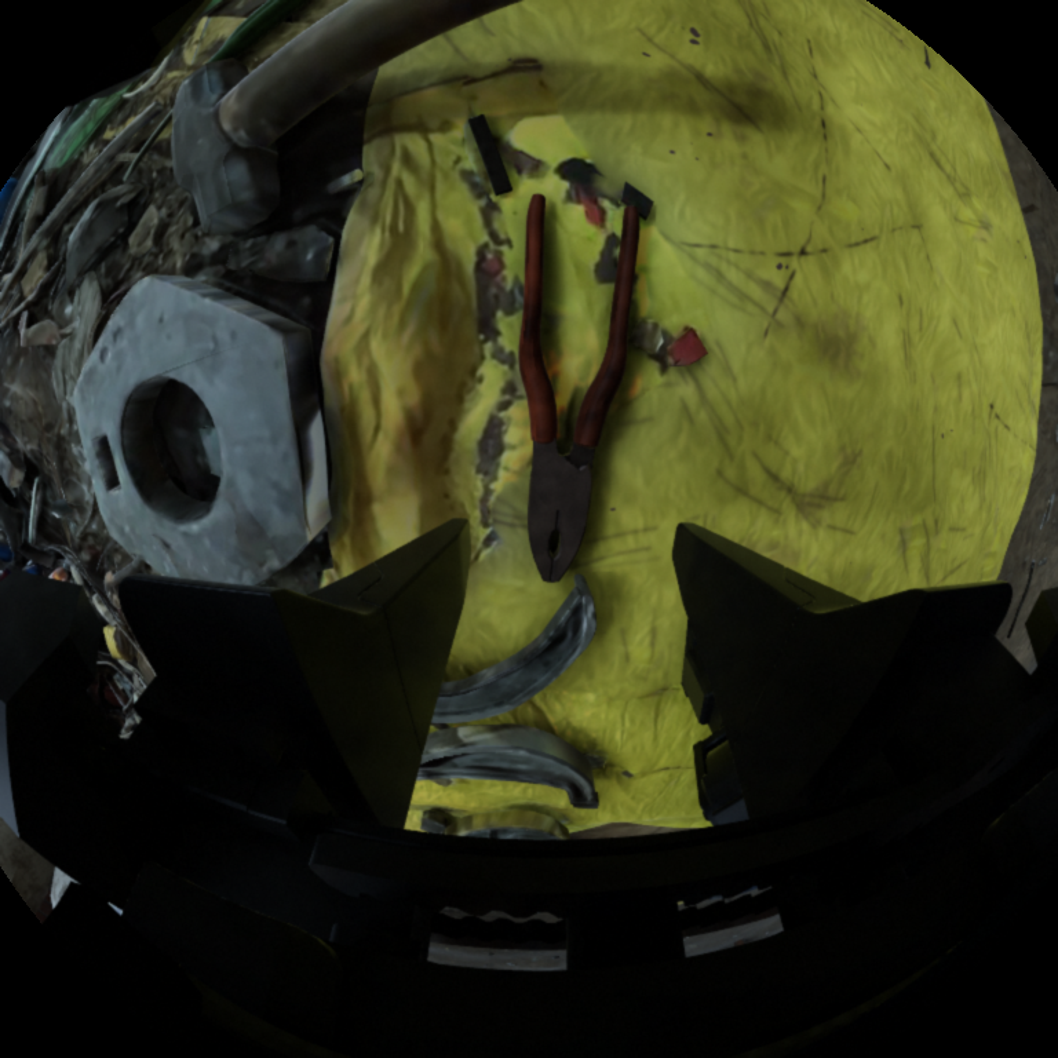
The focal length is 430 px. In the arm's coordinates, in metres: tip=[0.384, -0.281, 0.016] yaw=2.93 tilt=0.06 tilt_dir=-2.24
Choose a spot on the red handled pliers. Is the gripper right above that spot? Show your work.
Red handled pliers: at (569, 474)
Going straight down, the gripper lands at: (551, 450)
Gap right in the image ≈ 0.010 m
Gap up in the image ≈ -0.011 m
Image right, in the arm's axes = (cos(yaw), sin(yaw)) = (cos(2.93), sin(2.93)) = (-0.978, 0.210)
Image up, in the arm's axes = (-sin(yaw), cos(yaw)) = (-0.210, -0.978)
Move = gap right × image right + gap up × image up = 0.010 × (-0.978, 0.210) + (-0.011) × (-0.210, -0.978) = (-0.007, 0.013) m
Goal = tip + move = (0.384, -0.281) + (-0.007, 0.013) = (0.377, -0.268) m
Distance to move = √((-0.007)² + 0.013²) = 0.015 m
Lined up (within 0.02 m)? 0.015 < 0.02, so yes
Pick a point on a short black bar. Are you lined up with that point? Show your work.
Short black bar: at (496, 179)
Going straight down, the gripper lands at: (551, 450)
Gap right in the image ≈ -0.027 m
Gap up in the image ≈ 0.137 m
Image right, in the arm's axes = (cos(yaw), sin(yaw)) = (cos(2.93), sin(2.93)) = (-0.978, 0.210)
Image up, in the arm's axes = (-sin(yaw), cos(yaw)) = (-0.210, -0.978)
Move = gap right × image right + gap up × image up = -0.027 × (-0.978, 0.210) + 0.137 × (-0.210, -0.978) = (-0.002, -0.140) m
Goal = tip + move = (0.384, -0.281) + (-0.002, -0.140) = (0.382, -0.421) m
Distance to move = √((-0.002)² + (-0.140)²) = 0.140 m
Lined up (within 0.02 m)? 0.140 ≥ 0.02, so no
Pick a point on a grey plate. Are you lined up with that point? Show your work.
Grey plate: at (258, 529)
Going straight down, the gripper lands at: (551, 450)
Gap right in the image ≈ -0.135 m
Gap up in the image ≈ -0.024 m
Image right, in the arm's axes = (cos(yaw), sin(yaw)) = (cos(2.93), sin(2.93)) = (-0.978, 0.210)
Image up, in the arm's axes = (-sin(yaw), cos(yaw)) = (-0.210, -0.978)
Move = gap right × image right + gap up × image up = -0.135 × (-0.978, 0.210) + (-0.024) × (-0.210, -0.978) = (0.137, -0.005) m
Goal = tip + move = (0.384, -0.281) + (0.137, -0.005) = (0.521, -0.286) m
Distance to move = √(0.137² + (-0.005)²) = 0.137 m
Lined up (within 0.02 m)? 0.137 ≥ 0.02, so no
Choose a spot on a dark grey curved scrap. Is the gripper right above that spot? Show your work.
Dark grey curved scrap: at (559, 762)
Going straight down, the gripper lands at: (551, 450)
Gap right in the image ≈ 0.013 m
Gap up in the image ≈ -0.202 m
Image right, in the arm's axes = (cos(yaw), sin(yaw)) = (cos(2.93), sin(2.93)) = (-0.978, 0.210)
Image up, in the arm's axes = (-sin(yaw), cos(yaw)) = (-0.210, -0.978)
Move = gap right × image right + gap up × image up = 0.013 × (-0.978, 0.210) + (-0.202) × (-0.210, -0.978) = (0.030, 0.200) m
Goal = tip + move = (0.384, -0.281) + (0.030, 0.200) = (0.414, -0.081) m
Distance to move = √(0.030² + 0.200²) = 0.202 m
Lined up (within 0.02 m)? 0.202 ≥ 0.02, so no
